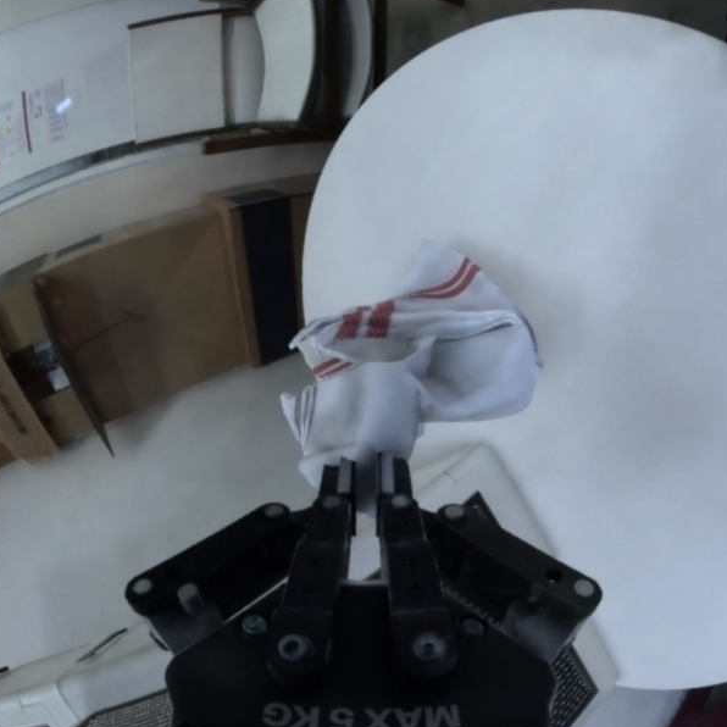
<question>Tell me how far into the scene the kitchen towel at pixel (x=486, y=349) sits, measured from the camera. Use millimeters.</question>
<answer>160</answer>
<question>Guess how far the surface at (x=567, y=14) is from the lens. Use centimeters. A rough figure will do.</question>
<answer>14</answer>
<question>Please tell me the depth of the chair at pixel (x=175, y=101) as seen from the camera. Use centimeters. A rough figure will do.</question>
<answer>81</answer>
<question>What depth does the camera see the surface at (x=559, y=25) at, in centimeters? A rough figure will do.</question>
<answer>15</answer>
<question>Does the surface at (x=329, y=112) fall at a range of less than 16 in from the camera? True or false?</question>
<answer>False.</answer>
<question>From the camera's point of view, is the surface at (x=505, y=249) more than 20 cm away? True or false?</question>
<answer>True.</answer>
